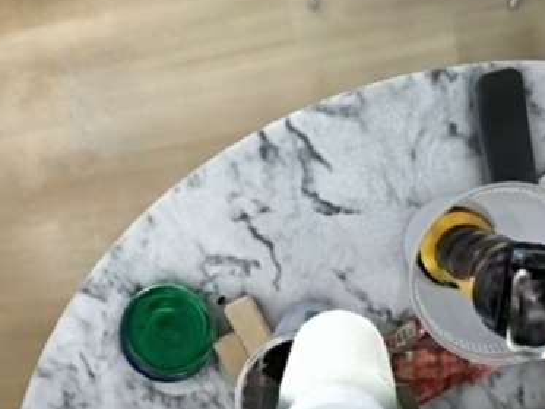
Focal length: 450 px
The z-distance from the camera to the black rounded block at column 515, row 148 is 36.2 cm.
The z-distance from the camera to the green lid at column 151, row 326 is 42.8 cm.
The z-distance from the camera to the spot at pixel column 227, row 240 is 42.1 cm.
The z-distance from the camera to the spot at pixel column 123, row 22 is 118.1 cm.
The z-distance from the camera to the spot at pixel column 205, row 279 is 42.6 cm.
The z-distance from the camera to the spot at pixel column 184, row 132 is 118.2 cm.
